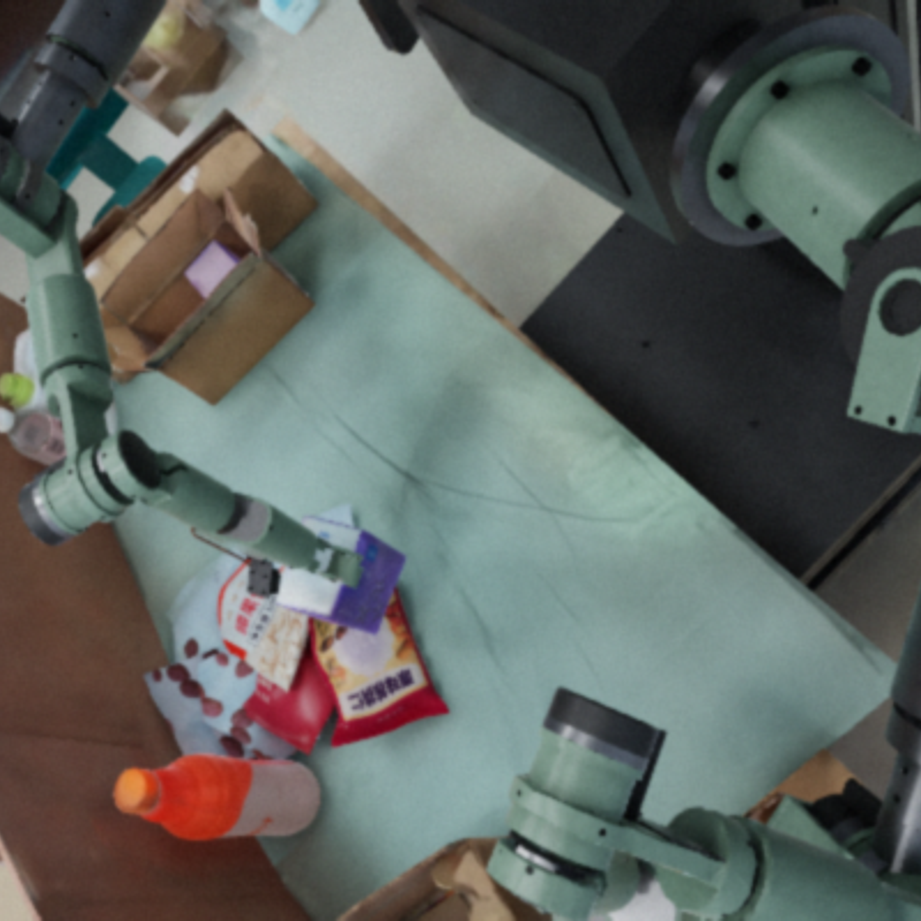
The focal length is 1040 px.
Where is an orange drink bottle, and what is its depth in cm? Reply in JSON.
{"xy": [259, 800], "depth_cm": 114.0}
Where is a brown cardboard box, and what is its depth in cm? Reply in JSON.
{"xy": [217, 323], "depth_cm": 142.6}
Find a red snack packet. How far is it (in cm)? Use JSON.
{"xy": [309, 714], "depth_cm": 125.1}
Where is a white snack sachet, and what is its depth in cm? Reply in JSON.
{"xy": [180, 708], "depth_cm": 132.0}
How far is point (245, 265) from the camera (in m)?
1.358
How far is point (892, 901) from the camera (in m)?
0.597
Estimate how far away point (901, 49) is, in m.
0.673
